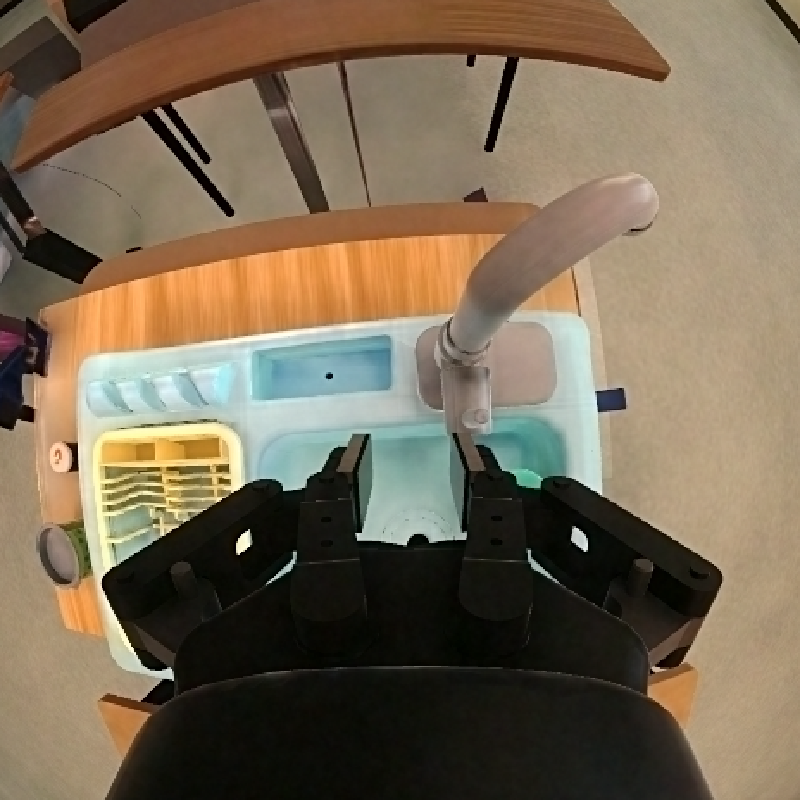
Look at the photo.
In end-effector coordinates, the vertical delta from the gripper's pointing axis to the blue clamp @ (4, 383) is 0.7cm up.
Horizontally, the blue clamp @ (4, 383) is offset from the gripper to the left.
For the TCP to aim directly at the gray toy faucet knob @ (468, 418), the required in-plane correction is 2.6cm to the right and 0.5cm up.
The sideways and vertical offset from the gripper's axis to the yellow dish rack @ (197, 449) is 16.4cm to the left and 5.1cm down.
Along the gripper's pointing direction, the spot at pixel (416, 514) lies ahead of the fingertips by 13.2cm.
